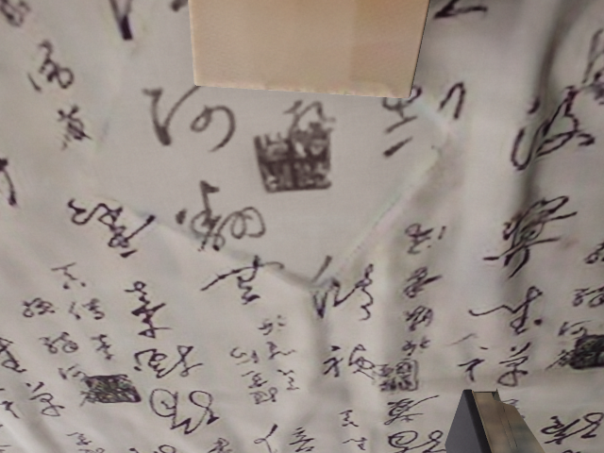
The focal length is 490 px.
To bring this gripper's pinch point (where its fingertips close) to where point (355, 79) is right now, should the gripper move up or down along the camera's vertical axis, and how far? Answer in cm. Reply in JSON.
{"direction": "up", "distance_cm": 6.4}

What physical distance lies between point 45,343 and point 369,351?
192 mm

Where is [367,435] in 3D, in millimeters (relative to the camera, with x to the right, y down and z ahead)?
(47, 149, 353)

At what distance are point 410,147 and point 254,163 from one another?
0.223 ft

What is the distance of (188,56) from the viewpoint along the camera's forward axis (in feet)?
0.619

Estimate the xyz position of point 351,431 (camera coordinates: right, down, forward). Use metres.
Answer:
(0.035, 0.147, 0.354)

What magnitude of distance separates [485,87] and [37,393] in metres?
0.324

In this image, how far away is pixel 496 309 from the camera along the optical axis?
266 millimetres

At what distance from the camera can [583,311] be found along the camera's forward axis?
10.81 inches

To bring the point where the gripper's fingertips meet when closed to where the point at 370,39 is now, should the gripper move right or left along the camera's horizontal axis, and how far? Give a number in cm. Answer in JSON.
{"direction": "right", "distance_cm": 3.7}

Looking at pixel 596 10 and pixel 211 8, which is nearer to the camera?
pixel 211 8

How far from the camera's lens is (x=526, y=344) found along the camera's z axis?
11.43 inches

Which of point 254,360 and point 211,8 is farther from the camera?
point 254,360

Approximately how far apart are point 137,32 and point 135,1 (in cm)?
1.1

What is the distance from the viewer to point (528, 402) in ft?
1.081

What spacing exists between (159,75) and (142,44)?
1.2cm

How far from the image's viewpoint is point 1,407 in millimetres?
331

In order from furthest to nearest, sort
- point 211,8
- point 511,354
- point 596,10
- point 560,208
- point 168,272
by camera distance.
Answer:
1. point 511,354
2. point 168,272
3. point 560,208
4. point 596,10
5. point 211,8

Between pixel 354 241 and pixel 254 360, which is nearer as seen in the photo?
pixel 354 241

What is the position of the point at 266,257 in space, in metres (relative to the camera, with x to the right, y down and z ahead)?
(-0.018, 0.016, 0.251)

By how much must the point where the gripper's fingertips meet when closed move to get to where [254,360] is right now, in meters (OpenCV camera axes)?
(-0.010, 0.058, 0.190)

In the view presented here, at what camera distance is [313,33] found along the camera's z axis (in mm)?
126

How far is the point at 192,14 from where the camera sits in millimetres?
123

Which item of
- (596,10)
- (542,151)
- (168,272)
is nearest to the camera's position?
(596,10)

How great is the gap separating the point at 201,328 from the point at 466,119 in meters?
0.183

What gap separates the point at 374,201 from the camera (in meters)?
0.230

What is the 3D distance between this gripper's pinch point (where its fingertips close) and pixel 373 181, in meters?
0.130
